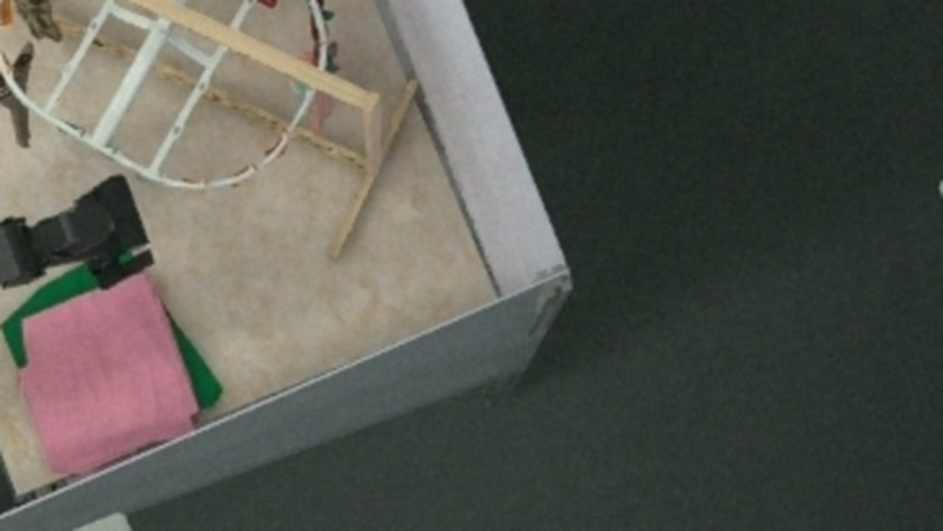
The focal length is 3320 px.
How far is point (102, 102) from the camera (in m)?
4.620
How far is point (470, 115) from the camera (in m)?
4.047
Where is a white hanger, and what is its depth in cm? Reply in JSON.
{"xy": [161, 32], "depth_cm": 412.1}
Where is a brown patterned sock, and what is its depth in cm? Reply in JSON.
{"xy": [34, 9], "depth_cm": 430.8}
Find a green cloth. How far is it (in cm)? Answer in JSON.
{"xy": [40, 299], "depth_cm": 456.2}
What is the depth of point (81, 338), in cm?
453.6
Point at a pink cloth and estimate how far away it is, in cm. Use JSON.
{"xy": [94, 387], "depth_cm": 452.2}
